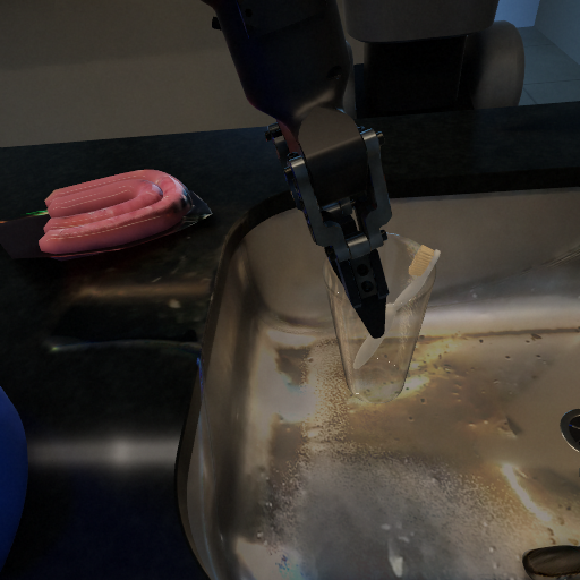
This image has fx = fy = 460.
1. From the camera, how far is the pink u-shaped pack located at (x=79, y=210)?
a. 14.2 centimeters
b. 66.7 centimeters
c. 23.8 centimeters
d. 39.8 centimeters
d.
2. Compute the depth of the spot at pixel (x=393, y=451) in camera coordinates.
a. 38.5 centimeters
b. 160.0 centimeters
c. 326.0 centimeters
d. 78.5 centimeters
a.
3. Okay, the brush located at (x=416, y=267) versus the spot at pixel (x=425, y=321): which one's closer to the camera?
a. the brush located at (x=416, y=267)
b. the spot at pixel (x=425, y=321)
a.
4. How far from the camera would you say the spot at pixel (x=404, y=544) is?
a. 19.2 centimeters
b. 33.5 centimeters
b.
